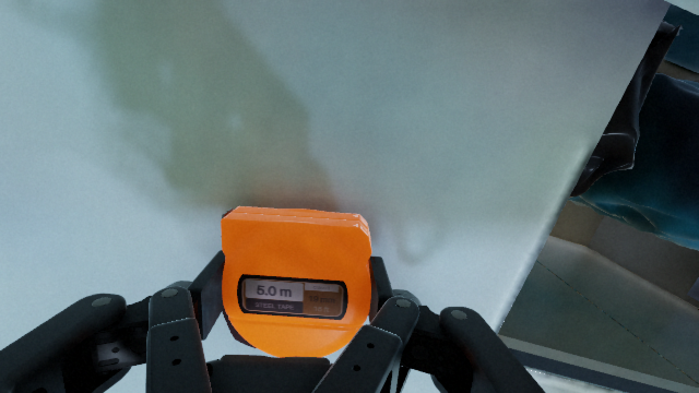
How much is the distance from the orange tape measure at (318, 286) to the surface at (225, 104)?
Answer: about 9.8 cm
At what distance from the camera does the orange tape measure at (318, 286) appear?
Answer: about 13.4 cm
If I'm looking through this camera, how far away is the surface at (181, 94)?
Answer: about 15.4 cm
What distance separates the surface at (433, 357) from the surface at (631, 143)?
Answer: about 30.2 cm
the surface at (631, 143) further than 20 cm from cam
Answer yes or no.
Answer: yes
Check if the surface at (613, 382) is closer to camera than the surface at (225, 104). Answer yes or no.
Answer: no
